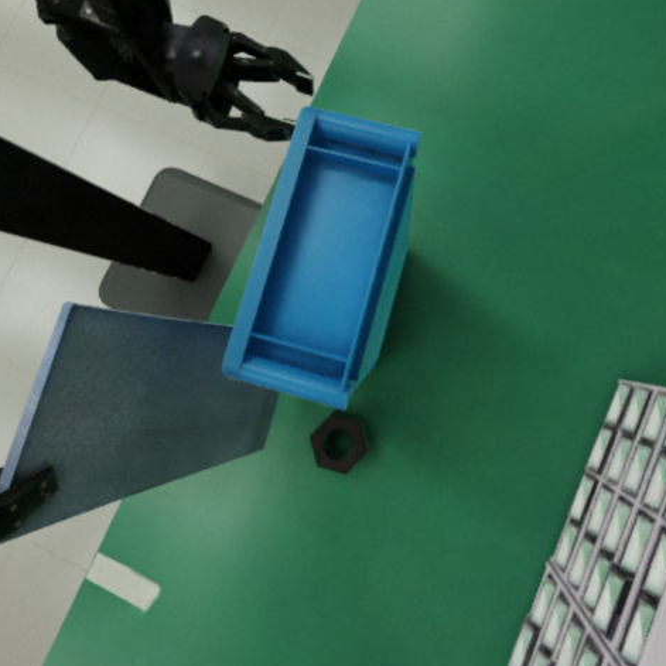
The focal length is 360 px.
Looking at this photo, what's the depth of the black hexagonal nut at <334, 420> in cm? 61.8
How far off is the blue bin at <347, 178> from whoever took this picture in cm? 30.0
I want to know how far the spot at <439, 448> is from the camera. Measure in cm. 63.4
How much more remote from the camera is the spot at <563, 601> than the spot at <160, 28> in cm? 16.6
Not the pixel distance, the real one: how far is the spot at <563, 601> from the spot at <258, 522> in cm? 49.7
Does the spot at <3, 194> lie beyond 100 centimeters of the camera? nope
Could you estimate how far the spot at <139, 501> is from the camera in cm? 73.3
